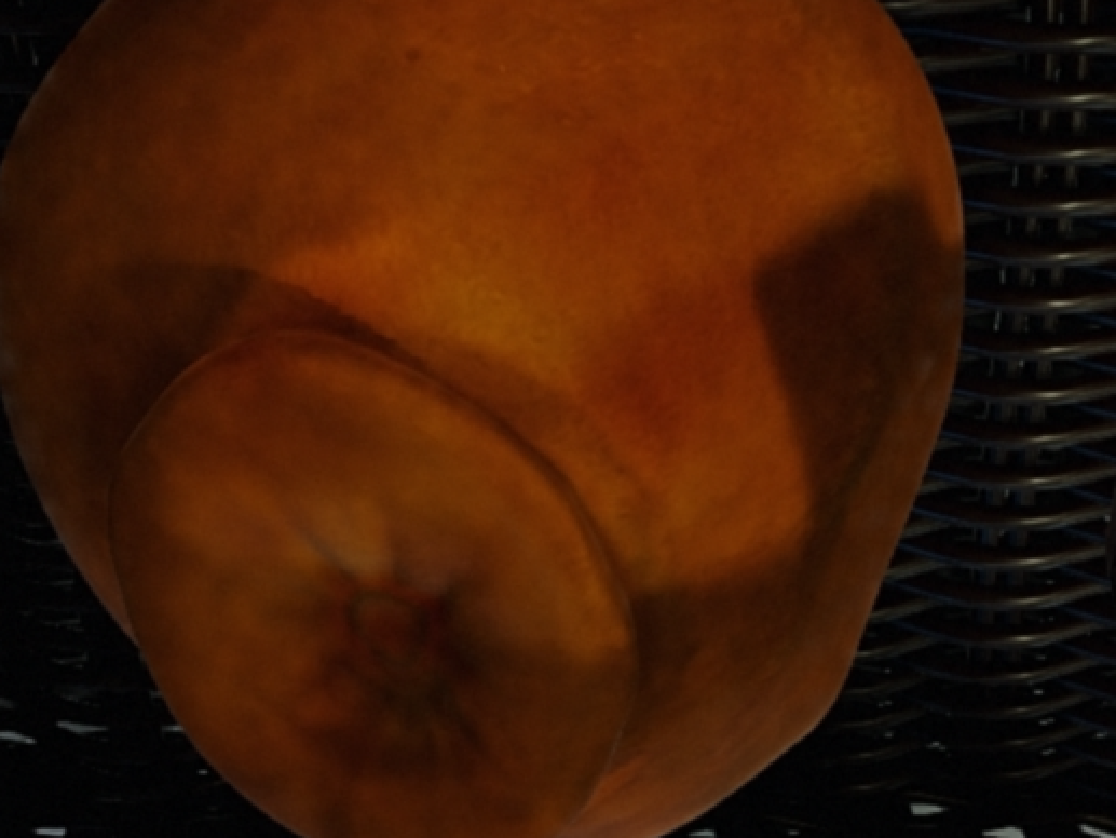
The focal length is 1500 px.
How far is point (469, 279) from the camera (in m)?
0.092
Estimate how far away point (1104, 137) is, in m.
0.146
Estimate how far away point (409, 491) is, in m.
0.083
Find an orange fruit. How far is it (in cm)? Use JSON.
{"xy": [596, 383], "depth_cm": 9.5}
